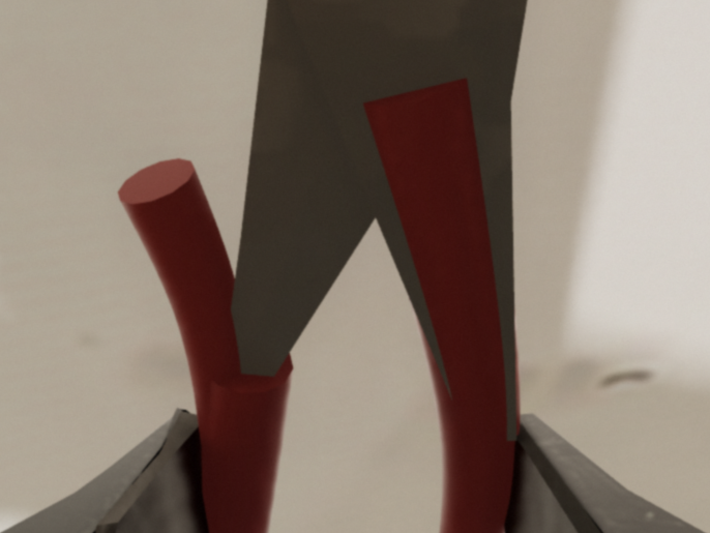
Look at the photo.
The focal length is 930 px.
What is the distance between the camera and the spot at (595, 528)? about 9.6 cm
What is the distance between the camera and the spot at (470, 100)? about 10.2 cm
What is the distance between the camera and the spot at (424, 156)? about 10.3 cm
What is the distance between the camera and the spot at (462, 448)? about 13.2 cm
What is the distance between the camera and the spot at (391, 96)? about 10.1 cm
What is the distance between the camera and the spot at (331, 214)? about 11.3 cm
